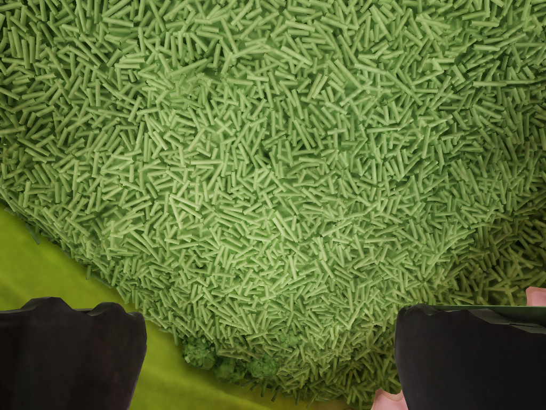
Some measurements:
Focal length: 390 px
Q: What's the range from the camera to the spot at [170, 20]?
A: about 14.2cm
Q: How far is the spot at [47, 236] to the spot at [170, 20]?
A: about 10.9cm
Q: 25cm: is the spot at [7, 274] farther than that from the camera? True or false?
A: false
Q: From where the camera is, is the spot at [123, 84] the more distant one compared to the spot at [47, 236]? True or false?
A: false
Q: Which is at a greater distance from the camera, the spot at [433, 76] or the spot at [84, 340]?
A: the spot at [433, 76]
Q: What distance is the spot at [337, 140] from the camera at?
A: about 15.4cm
Q: Roughly how far is the spot at [433, 76] from the spot at [337, 140] in the actual scene?
A: about 4.4cm
